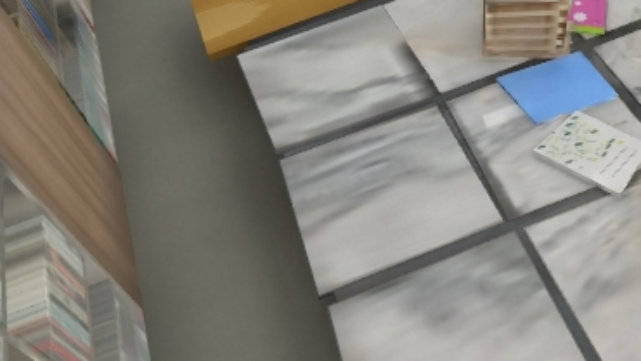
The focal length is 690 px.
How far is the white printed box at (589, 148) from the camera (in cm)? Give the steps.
True size ≈ 28.0 cm
Edges: (554, 131), (635, 171)
Size in the image = sqrt((635 - 554)^2 + (171 - 131)^2) = 90 px
Depth = focal length * true size / size in the image = 690 * 28.0 / 90 = 214.7 cm
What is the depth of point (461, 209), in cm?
221.8
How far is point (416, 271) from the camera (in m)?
2.115
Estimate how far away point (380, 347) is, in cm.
199.1
